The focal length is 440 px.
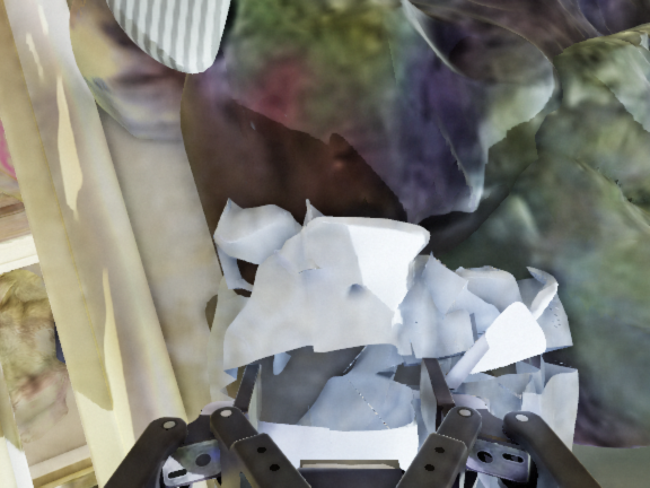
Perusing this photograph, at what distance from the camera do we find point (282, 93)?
208 mm

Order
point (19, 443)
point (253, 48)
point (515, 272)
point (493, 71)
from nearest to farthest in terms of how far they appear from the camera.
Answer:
point (253, 48) → point (493, 71) → point (515, 272) → point (19, 443)

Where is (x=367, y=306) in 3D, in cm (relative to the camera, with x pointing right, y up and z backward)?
(1.8, -2.6, -18.5)

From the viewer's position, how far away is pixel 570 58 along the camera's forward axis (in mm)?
241

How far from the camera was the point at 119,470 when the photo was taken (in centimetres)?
13.1

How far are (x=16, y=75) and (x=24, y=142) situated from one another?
30mm

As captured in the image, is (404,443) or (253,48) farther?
(253,48)

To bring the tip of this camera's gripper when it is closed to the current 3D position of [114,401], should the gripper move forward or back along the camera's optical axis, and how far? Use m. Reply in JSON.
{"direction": "back", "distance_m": 0.037}

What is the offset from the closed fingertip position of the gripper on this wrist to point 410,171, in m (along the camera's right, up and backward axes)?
(0.033, 0.098, -0.004)

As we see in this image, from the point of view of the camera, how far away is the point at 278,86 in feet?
0.679

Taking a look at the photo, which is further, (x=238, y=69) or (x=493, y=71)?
(x=493, y=71)

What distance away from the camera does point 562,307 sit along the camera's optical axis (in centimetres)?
23.9

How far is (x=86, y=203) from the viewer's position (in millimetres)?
223

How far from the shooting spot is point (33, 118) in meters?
0.187

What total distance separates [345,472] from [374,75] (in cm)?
16.2

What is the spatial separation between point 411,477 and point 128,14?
0.705ft

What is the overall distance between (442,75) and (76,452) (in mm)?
764

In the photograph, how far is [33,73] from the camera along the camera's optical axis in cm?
20.3

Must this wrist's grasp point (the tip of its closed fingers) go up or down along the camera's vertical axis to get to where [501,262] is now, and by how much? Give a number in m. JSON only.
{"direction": "up", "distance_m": 0.052}

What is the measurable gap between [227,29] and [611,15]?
28.1cm

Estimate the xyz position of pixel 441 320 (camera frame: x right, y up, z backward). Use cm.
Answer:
(5.6, -3.6, -21.2)

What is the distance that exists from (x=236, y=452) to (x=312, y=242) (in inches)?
3.53

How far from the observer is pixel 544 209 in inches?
9.19

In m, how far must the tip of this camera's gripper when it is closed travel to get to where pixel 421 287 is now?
0.058

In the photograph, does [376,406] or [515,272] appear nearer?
[376,406]

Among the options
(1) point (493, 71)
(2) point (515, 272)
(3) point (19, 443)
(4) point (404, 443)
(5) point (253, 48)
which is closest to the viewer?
(4) point (404, 443)

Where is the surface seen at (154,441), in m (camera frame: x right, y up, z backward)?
(-0.055, -0.064, -0.144)
